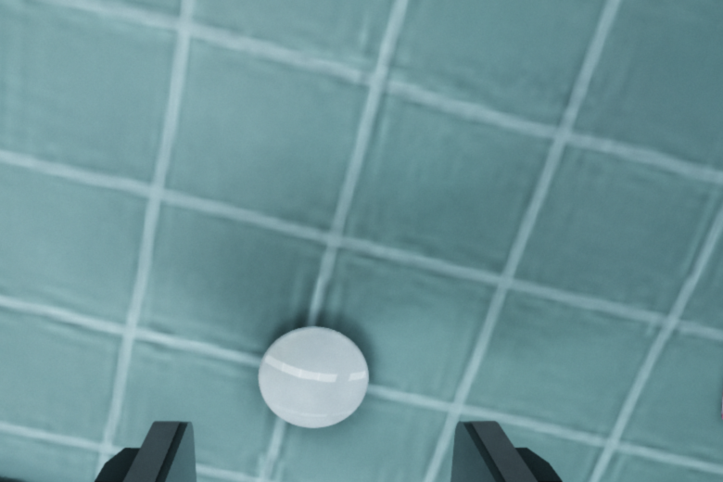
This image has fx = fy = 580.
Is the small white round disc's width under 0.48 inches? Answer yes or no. no
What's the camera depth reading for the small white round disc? 5.9 inches
